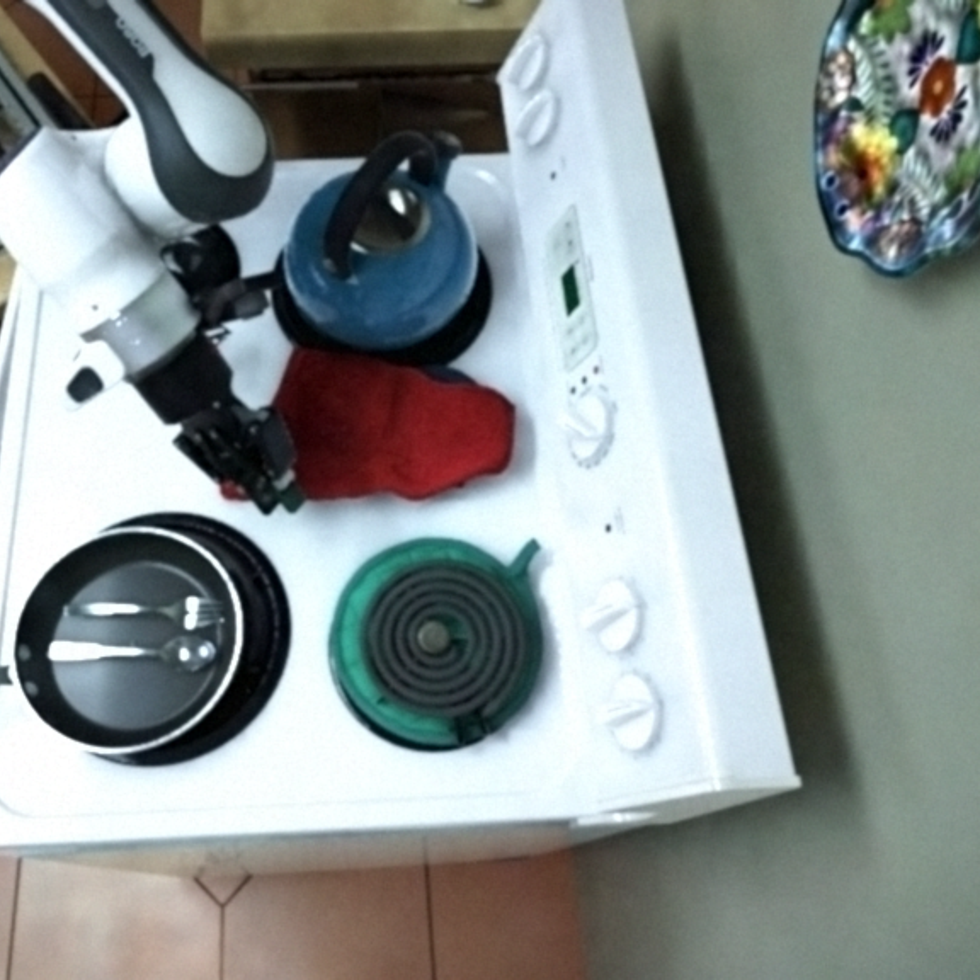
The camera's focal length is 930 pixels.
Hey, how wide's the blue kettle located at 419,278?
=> Around 0.194 meters, I'd say.
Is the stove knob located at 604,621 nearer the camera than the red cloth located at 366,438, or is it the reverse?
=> The stove knob is closer.
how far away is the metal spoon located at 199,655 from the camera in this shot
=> Close to 0.854 meters.
